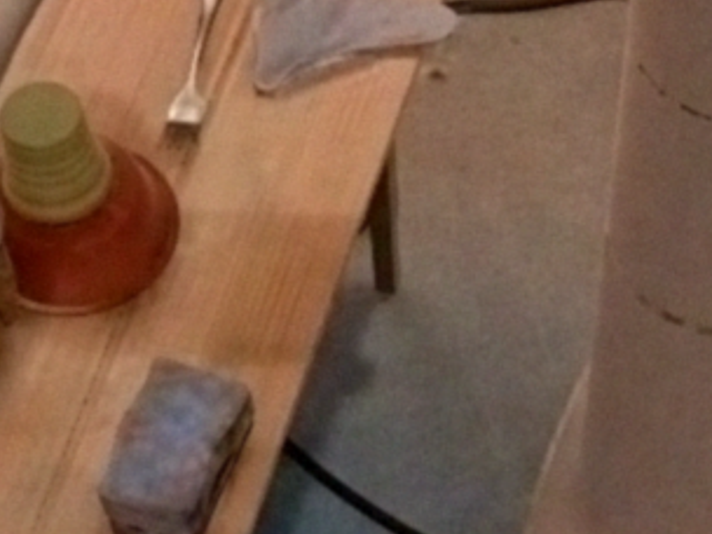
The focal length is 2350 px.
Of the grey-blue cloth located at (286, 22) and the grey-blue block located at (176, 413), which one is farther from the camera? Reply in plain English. The farther one is the grey-blue cloth.
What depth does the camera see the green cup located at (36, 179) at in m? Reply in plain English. It's 1.69 metres away.
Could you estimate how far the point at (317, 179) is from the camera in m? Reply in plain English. Maybe 1.81 metres.
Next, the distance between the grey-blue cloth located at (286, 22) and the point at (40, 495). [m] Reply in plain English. Straight line: 0.45 metres.
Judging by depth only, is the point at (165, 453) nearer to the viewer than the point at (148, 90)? Yep.
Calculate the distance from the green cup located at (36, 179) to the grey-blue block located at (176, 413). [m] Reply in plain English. About 0.21 metres, straight-line.
